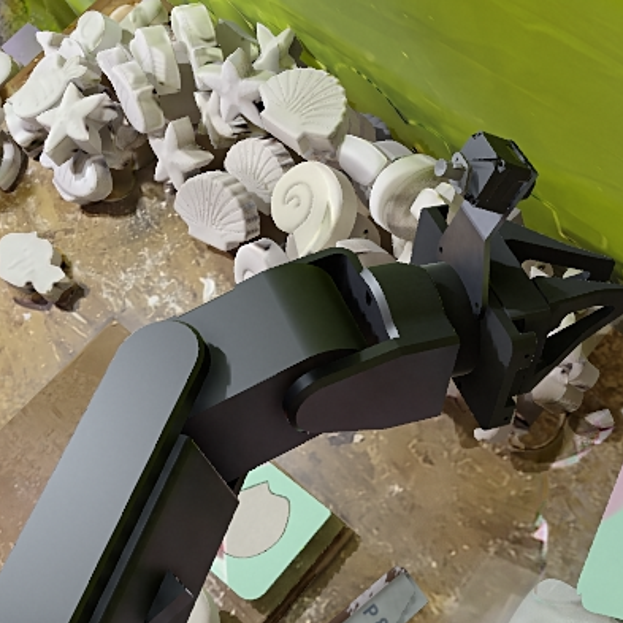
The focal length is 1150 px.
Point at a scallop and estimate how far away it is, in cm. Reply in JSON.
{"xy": [311, 99], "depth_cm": 85.8}
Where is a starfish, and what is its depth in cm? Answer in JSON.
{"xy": [78, 111], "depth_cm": 93.9}
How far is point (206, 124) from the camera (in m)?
0.955
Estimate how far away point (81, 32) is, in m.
1.024
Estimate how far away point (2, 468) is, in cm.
89.1
